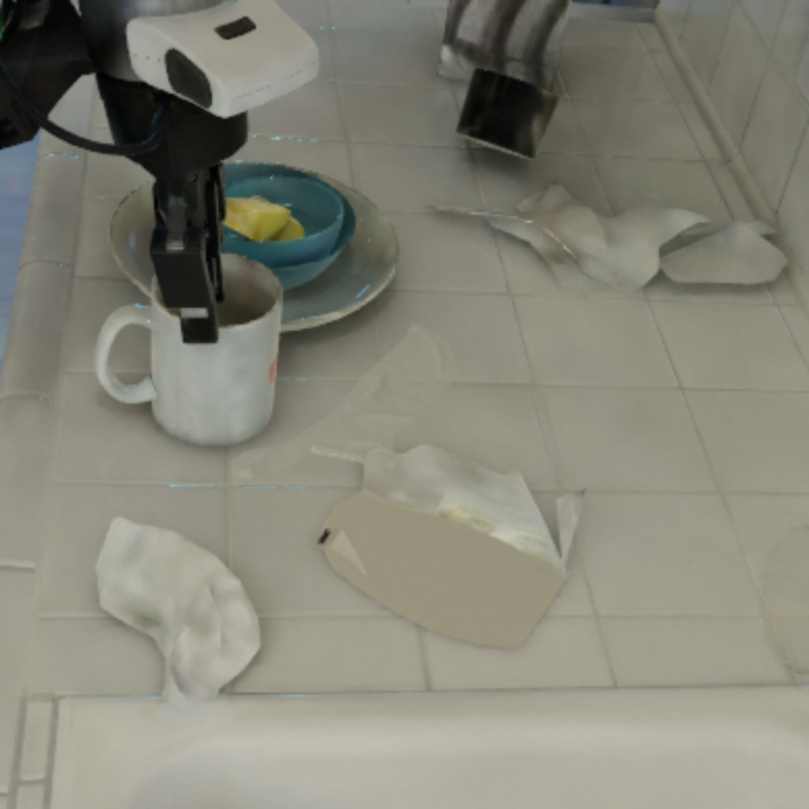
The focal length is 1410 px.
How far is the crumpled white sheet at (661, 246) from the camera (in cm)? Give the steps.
Physical size ≈ 24.8 cm
Endpoints: (491, 226), (785, 262)
Apparent size = √((785 − 491)² + (262 − 226)²) = 296 px
Distance from the camera = focal length × physical size / apparent size = 1410 × 24.8 / 296 = 118.1 cm
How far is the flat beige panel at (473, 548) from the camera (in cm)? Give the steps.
Physical size ≈ 15.2 cm
Endpoints: (339, 505), (565, 578)
Apparent size = √((565 − 339)² + (578 − 505)²) = 237 px
Distance from the camera = focal length × physical size / apparent size = 1410 × 15.2 / 237 = 90.4 cm
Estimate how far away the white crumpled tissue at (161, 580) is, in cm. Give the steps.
Physical size ≈ 11.3 cm
Endpoints: (119, 518), (229, 680)
Apparent size = √((229 − 119)² + (680 − 518)²) = 196 px
Distance from the camera = focal length × physical size / apparent size = 1410 × 11.3 / 196 = 81.3 cm
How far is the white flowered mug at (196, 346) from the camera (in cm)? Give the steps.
Physical size ≈ 11.3 cm
Endpoints: (97, 337), (276, 354)
Apparent size = √((276 − 97)² + (354 − 337)²) = 180 px
Distance from the camera = focal length × physical size / apparent size = 1410 × 11.3 / 180 = 88.5 cm
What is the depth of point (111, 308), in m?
1.032
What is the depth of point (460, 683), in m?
0.814
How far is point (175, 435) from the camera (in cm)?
93.5
